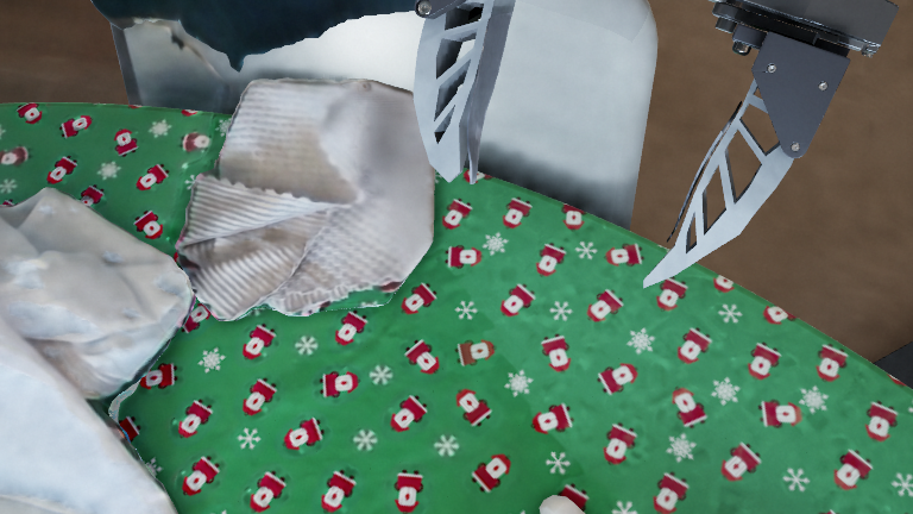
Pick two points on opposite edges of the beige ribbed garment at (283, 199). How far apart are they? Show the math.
True span: about 15.7 cm
Edges: (190, 199), (433, 199)
Span in the image = 433 - 190 = 243 px
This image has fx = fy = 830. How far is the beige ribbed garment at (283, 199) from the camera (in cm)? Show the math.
Distance from the camera = focal length * true span / span in the image = 830 * 15.7 / 243 = 53.6 cm
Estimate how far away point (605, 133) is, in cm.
50.0
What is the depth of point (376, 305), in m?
0.487
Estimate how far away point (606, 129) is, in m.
0.498
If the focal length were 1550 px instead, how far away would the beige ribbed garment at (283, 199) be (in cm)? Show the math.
Distance from the camera = focal length * true span / span in the image = 1550 * 15.7 / 243 = 100.1 cm
